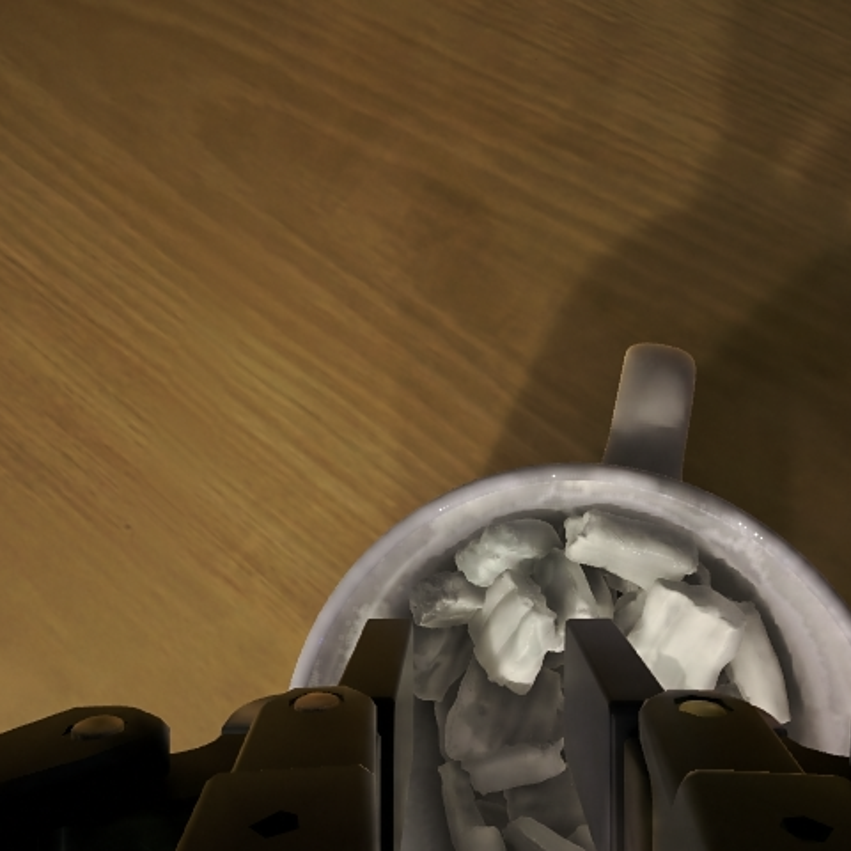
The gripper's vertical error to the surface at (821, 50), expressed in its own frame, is 16.2 centimeters up.
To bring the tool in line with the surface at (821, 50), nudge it right.
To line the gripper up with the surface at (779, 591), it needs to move 6.6 centimeters to the right.
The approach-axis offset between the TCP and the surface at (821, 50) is 13.7 centimeters.
